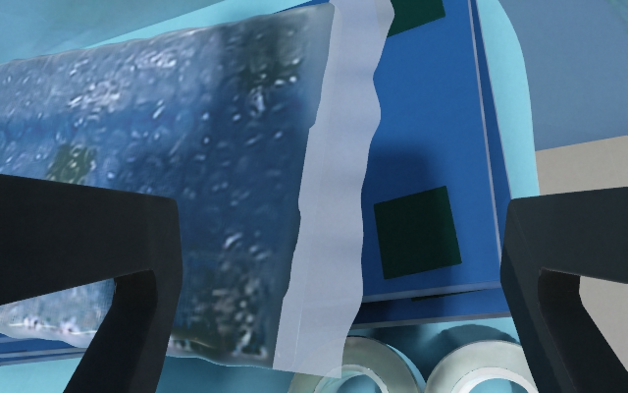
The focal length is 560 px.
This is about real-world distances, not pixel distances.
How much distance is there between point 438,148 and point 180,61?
0.345 ft

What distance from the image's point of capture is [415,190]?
0.561ft

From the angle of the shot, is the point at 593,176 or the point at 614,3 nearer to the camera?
the point at 614,3

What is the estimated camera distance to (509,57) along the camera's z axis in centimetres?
20.8

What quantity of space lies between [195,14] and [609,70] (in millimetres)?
257

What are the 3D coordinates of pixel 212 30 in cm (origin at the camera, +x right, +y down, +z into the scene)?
(-3.9, -6.3, 21.3)

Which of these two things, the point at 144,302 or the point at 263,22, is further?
the point at 263,22

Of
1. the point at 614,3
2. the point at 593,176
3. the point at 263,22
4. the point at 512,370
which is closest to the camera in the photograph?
the point at 512,370

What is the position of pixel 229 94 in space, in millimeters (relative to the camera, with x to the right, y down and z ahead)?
(-30, -36, 198)

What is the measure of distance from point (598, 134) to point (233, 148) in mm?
344

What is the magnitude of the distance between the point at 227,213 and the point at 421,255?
0.063 meters

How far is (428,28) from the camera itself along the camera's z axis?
19.1cm

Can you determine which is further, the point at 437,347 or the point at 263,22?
the point at 263,22

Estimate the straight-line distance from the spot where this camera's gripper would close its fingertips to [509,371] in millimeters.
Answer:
95

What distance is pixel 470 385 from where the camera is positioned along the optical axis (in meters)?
0.168

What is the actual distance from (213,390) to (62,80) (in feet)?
0.479

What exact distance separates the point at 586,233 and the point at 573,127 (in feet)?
1.297

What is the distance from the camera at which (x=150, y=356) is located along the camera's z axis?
0.074 meters

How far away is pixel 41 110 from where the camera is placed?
24.0 centimetres

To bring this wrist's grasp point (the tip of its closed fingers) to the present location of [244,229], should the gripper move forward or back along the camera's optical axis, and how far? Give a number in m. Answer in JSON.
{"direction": "forward", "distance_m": 0.085}

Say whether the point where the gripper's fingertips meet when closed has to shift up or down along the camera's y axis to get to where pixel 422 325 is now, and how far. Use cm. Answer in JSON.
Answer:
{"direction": "down", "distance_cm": 3.6}

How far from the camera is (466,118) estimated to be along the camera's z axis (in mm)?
173

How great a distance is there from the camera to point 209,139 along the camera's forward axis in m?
0.196

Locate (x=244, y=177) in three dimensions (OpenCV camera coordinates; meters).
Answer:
(-0.023, -0.006, 0.183)

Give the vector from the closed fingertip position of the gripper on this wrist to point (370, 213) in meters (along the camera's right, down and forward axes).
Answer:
(0.013, -0.002, 0.084)

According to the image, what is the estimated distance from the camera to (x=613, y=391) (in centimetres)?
6.6

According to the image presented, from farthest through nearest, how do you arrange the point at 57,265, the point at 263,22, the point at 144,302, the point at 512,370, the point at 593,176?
the point at 593,176, the point at 263,22, the point at 512,370, the point at 144,302, the point at 57,265
